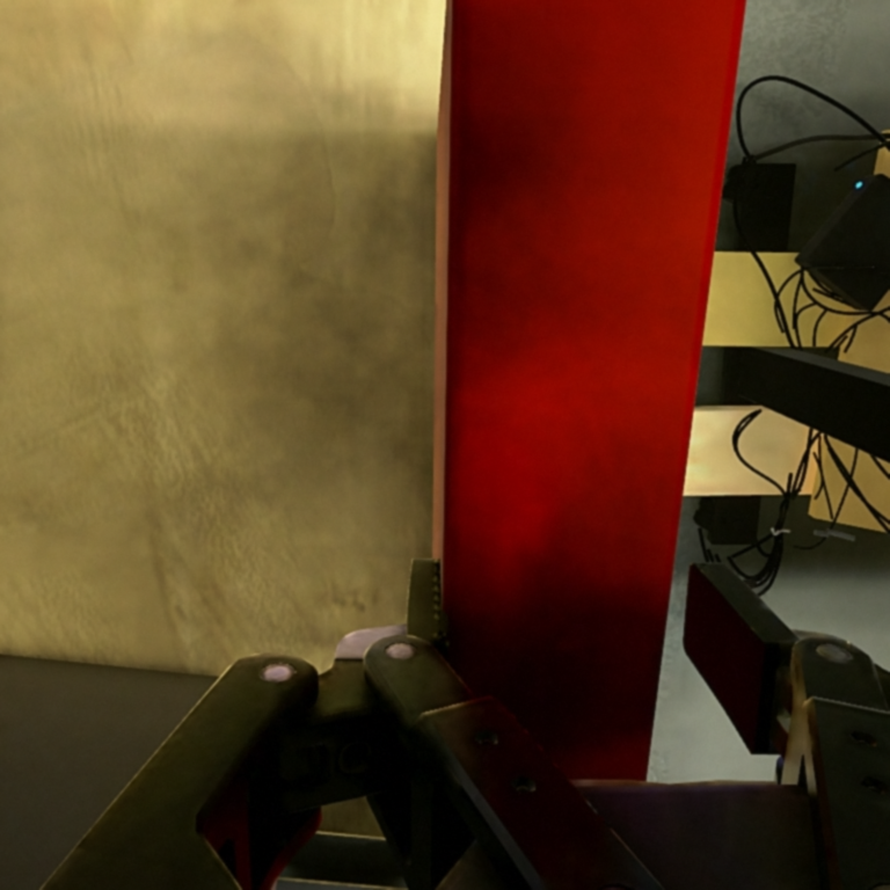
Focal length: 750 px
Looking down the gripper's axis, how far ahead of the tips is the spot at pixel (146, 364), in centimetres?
Still 17.7 centimetres.
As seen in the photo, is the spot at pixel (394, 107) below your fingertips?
No.
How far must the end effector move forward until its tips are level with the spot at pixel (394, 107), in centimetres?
17.7 centimetres more.
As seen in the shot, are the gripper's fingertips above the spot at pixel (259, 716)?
Yes.
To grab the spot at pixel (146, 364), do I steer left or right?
It's left for the spot at pixel (146, 364).
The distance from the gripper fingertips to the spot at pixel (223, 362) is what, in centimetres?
Around 21.6 centimetres, I'd say.
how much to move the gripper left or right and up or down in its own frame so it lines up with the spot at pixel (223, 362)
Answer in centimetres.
Move the gripper 12.1 centimetres left and 3.0 centimetres up.
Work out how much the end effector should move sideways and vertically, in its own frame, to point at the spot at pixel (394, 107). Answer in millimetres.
Shift 43 millimetres left and 134 millimetres up.
